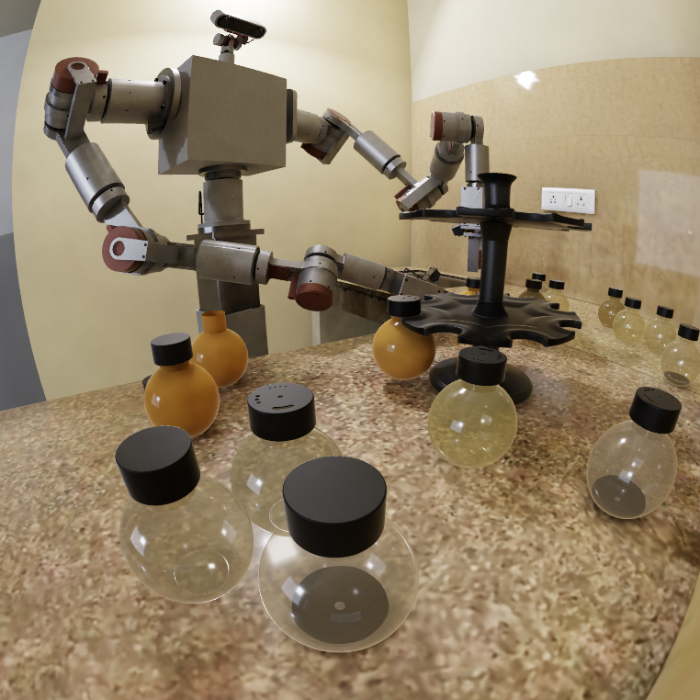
Operator: which is deeper the orange spice jar at pixel (188, 385) or the spot at (602, 116)
A) the spot at (602, 116)
B) the orange spice jar at pixel (188, 385)
Robot: A) the spot at (602, 116)
Operator: Which one is closer to the lens, the spot at (527, 658) or the black rotating spice rack at pixel (492, 309), in this image?
A) the spot at (527, 658)
B) the black rotating spice rack at pixel (492, 309)
Robot: A) the spot at (527, 658)
Operator: What's the depth to the spot at (597, 165)?
A) 7757 millimeters
B) 1805 millimeters
C) 3742 millimeters
D) 871 millimeters
Robot: D) 871 millimeters
Operator: Please give distance of the orange spice jar at pixel (188, 385) from the spot at (527, 658).
A) 171 millimeters
B) 337 millimeters
Robot: B) 337 millimeters
Operator: I'd like the distance from the camera to the spot at (423, 129).
A) 1501 millimeters
B) 2180 millimeters
C) 3168 millimeters
D) 1033 millimeters
Robot: A) 1501 millimeters
Operator: The spot at (523, 265) vs the spot at (640, 246): is the first one farther from the camera?
A) No
B) Yes
Robot: B) Yes
Operator: is the spot at (182, 225) closer than 900 millimeters to the camera
A) No
B) Yes
Robot: A) No
